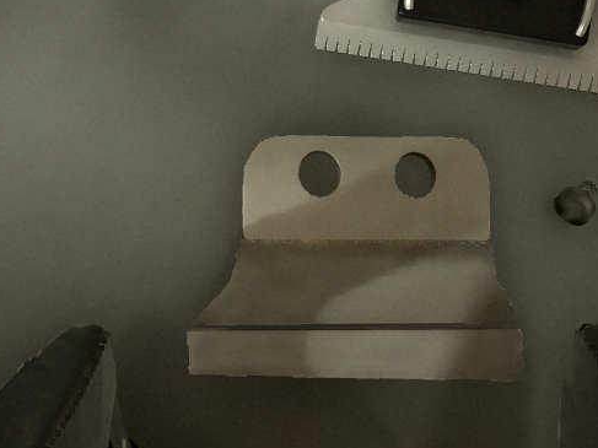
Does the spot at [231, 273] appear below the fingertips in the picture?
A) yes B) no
B
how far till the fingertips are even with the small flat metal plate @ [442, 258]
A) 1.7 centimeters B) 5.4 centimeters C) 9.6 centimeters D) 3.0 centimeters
A
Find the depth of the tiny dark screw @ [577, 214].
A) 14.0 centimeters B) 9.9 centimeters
B
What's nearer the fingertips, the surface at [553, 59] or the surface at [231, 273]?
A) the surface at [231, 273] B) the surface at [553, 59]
A
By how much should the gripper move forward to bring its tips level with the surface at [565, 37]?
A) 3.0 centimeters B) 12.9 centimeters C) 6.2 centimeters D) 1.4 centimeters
A
